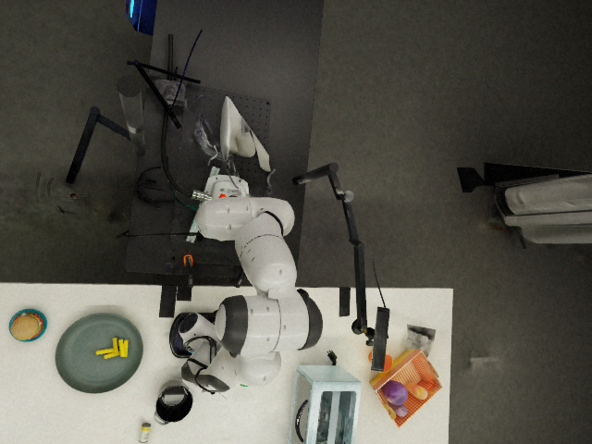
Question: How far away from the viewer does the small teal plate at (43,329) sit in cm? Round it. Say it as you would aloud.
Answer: one hundred twenty-two centimetres

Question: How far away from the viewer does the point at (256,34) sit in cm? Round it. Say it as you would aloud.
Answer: one hundred forty-six centimetres

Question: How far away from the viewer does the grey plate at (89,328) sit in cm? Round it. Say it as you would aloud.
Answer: one hundred twenty-six centimetres

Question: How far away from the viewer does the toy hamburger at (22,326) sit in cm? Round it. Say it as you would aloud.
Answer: one hundred fifteen centimetres

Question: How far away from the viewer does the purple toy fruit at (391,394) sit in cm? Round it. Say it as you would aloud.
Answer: one hundred fifty-one centimetres

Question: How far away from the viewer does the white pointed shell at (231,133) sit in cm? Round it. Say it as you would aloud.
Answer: one hundred forty centimetres

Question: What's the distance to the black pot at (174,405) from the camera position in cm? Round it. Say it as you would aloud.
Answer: one hundred thirty-five centimetres

